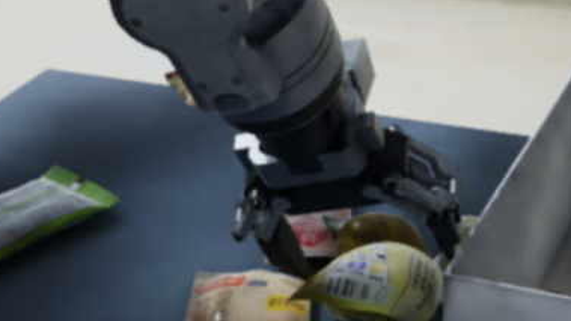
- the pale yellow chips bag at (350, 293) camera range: 772 millimeters
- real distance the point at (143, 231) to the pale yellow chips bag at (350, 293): 226 millimeters
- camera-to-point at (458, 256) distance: 661 millimeters
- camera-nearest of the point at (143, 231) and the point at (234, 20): the point at (234, 20)
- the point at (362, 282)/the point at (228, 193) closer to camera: the point at (362, 282)
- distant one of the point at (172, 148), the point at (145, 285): the point at (172, 148)
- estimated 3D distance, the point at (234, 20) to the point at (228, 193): 452 millimeters
